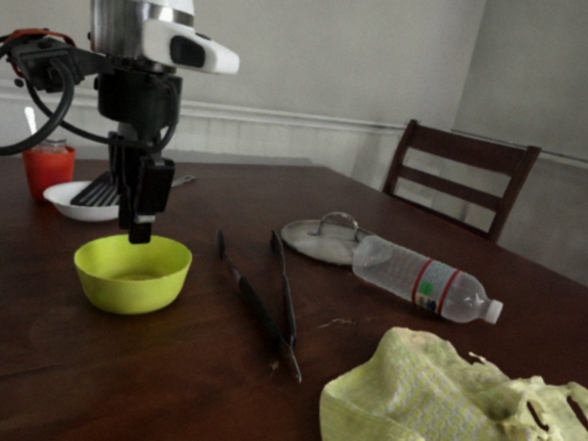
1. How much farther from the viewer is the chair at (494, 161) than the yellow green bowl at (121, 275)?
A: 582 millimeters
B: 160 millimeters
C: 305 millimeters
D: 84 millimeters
A
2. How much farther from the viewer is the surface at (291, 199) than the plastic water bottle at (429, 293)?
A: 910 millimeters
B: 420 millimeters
B
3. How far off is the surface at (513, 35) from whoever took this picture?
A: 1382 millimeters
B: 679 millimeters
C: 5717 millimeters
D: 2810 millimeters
A
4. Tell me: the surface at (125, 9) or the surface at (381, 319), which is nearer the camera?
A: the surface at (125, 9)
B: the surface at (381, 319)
A
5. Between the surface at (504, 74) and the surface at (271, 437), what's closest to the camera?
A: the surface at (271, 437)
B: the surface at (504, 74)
A
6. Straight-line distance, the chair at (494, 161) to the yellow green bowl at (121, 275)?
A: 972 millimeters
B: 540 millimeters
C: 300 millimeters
A
